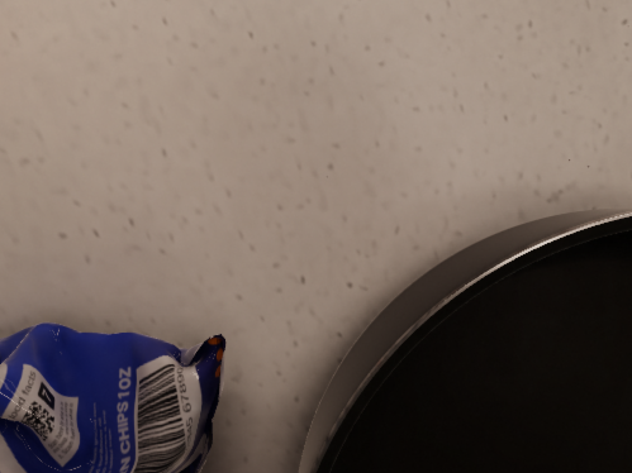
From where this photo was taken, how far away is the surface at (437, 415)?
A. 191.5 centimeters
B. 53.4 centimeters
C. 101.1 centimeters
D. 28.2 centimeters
D.
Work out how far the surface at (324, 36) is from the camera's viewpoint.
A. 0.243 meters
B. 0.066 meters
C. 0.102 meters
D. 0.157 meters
A.
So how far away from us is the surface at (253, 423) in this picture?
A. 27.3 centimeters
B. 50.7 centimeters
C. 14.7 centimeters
A.
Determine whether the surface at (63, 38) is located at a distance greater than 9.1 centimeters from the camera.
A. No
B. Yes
B.
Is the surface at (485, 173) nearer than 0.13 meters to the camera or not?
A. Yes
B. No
B.
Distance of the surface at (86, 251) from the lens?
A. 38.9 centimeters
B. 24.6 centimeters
B.
